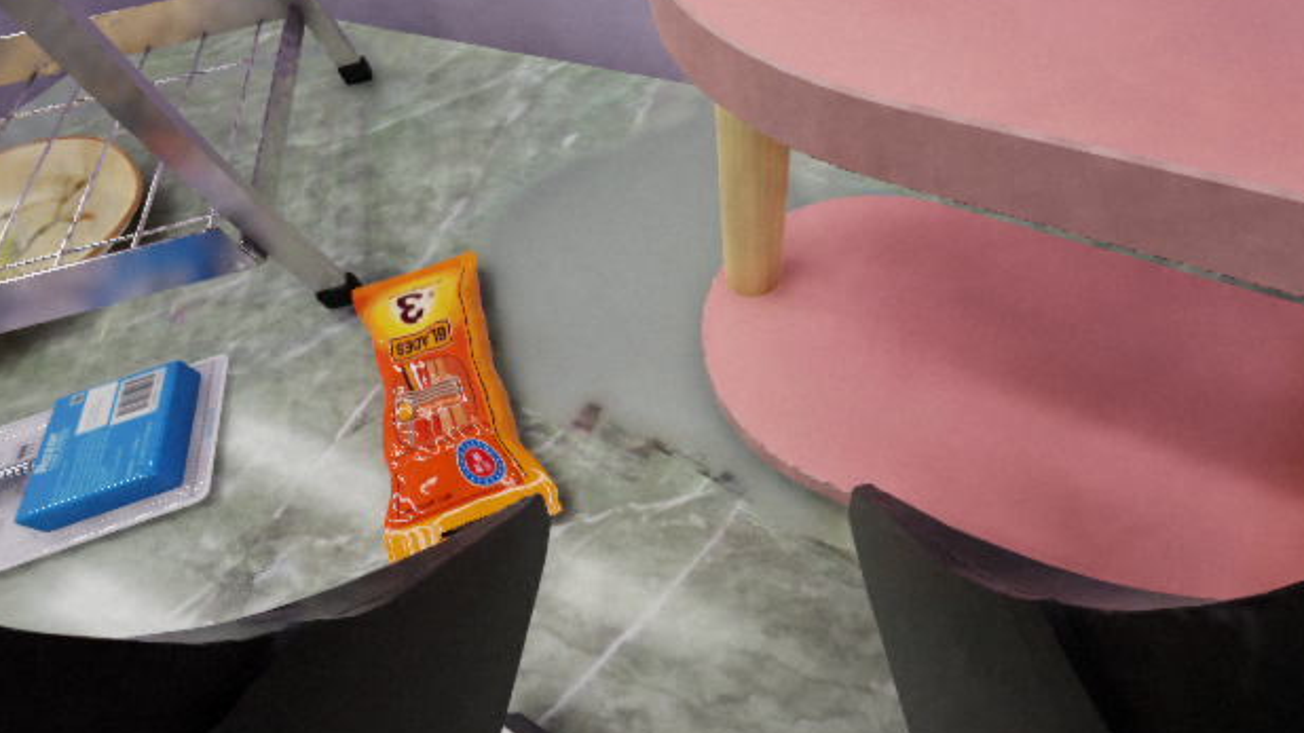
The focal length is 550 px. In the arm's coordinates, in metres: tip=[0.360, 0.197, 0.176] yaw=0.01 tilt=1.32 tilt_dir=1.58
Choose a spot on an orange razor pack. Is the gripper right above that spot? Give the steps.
Orange razor pack: pixel (438, 393)
Going straight down, the gripper lands at: (717, 579)
Gap right in the picture ≈ -0.135 m
Gap up in the picture ≈ 0.091 m
Picture right, in the arm's axes = (cos(yaw), sin(yaw)) = (cos(0.01), sin(0.01)) = (1.000, 0.010)
Picture up, in the arm's axes = (-sin(yaw), cos(yaw)) = (-0.010, 1.000)
Move = gap right * picture right + gap up * picture up = -0.135 * (1.000, 0.010) + 0.091 * (-0.010, 1.000) = (-0.136, 0.090) m
New position = tip + move = (0.360, 0.197) + (-0.136, 0.090) = (0.224, 0.287) m
Distance to move = sqrt((-0.136)^2 + 0.090^2) = 0.163 m
Lined up (within 0.02 m)? 0.163 >= 0.02, so no
